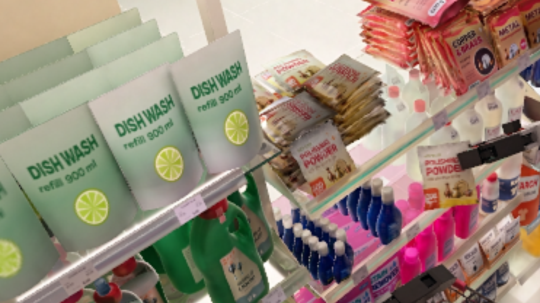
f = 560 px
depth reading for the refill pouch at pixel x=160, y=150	0.92 meters
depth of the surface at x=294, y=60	1.42 meters
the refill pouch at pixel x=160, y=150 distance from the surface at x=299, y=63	0.59 meters
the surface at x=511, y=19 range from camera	1.41 meters
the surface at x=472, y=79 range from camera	1.38 meters
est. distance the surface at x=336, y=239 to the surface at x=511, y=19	0.73 meters
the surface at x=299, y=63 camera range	1.41 meters
